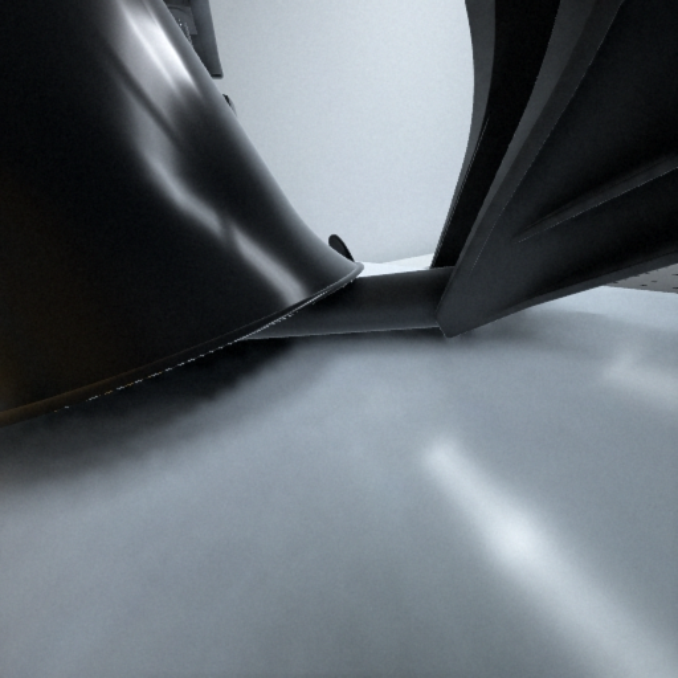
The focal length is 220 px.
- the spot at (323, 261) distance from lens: 8.9 centimeters
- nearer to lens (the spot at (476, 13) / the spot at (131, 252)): The spot at (131, 252)
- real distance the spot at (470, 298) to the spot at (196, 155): 10.0 centimeters
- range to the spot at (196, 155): 6.6 centimeters
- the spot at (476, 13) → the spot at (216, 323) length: 14.3 centimeters
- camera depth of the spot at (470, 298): 7.8 centimeters
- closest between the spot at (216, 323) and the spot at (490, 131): The spot at (216, 323)
